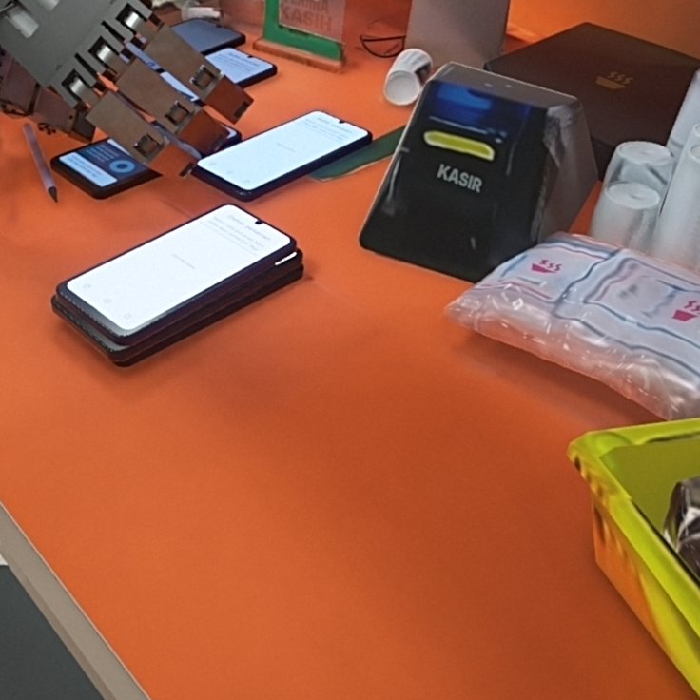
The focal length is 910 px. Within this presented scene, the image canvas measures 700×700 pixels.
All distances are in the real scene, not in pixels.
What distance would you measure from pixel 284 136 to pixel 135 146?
18.2 centimetres

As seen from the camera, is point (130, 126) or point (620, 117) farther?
point (620, 117)

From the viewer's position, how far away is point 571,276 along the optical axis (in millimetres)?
622

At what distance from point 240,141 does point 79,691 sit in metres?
0.526

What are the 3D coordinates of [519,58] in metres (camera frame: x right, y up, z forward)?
(0.174, 0.300, 0.931)

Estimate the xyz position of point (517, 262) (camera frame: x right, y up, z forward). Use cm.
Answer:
(11.6, 6.2, 64.1)

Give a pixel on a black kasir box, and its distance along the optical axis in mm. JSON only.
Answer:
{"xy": [471, 130], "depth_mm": 682}

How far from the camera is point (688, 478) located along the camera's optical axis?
483mm

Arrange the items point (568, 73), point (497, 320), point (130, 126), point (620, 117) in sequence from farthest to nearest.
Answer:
1. point (568, 73)
2. point (620, 117)
3. point (130, 126)
4. point (497, 320)

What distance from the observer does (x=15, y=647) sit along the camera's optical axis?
87.7cm

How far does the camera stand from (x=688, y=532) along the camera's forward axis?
0.455 meters

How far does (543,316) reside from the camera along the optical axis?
1.927ft

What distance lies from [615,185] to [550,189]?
0.078 metres

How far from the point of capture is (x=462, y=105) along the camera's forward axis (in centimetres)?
69.5

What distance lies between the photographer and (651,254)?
72.3 centimetres

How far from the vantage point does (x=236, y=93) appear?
0.700 meters

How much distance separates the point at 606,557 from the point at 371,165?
1.419 ft

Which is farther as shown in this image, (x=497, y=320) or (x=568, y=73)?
(x=568, y=73)
